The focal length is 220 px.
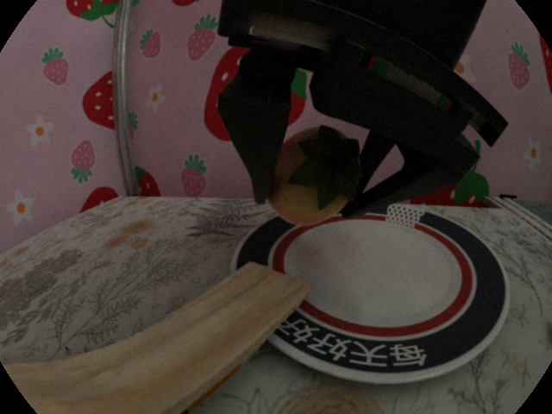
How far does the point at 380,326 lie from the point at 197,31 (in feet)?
1.533

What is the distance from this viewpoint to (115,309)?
0.099 m

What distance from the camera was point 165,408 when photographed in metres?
0.034

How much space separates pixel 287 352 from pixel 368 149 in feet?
0.351

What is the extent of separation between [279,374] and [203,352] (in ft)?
0.108

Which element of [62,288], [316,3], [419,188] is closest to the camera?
[316,3]

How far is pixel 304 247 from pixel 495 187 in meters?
0.367

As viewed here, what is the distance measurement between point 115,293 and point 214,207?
17.5 centimetres

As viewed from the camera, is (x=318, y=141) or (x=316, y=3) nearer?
(x=316, y=3)

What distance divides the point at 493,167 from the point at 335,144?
0.354 meters

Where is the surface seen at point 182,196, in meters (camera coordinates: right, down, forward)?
(-0.196, -0.023, 0.428)

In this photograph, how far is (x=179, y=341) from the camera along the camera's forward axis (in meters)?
0.060

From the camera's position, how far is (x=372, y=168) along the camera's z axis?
0.117 metres

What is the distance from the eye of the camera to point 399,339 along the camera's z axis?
0.066 metres

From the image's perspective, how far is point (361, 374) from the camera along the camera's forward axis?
0.052 meters

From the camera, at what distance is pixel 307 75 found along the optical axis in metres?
0.274

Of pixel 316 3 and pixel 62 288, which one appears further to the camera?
pixel 62 288

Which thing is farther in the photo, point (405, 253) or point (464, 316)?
point (405, 253)

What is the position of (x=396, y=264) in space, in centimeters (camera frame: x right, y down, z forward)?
(7.7, 3.7, 12.2)

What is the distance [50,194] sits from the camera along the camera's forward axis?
0.258 meters

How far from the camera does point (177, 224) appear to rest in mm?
226

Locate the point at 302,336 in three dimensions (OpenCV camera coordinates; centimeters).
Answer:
(1.0, 5.0, 7.3)

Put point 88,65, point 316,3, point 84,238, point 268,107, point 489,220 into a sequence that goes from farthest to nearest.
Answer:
point 88,65
point 84,238
point 489,220
point 268,107
point 316,3
